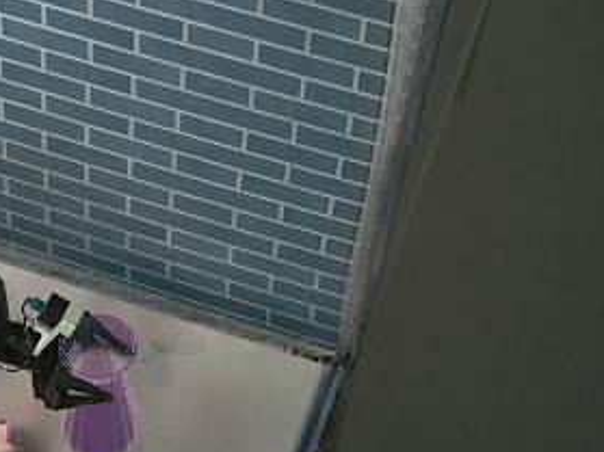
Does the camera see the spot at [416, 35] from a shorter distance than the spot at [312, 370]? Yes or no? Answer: Yes
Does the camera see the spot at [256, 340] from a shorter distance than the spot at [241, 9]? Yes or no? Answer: No
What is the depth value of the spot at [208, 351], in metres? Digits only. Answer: 2.33
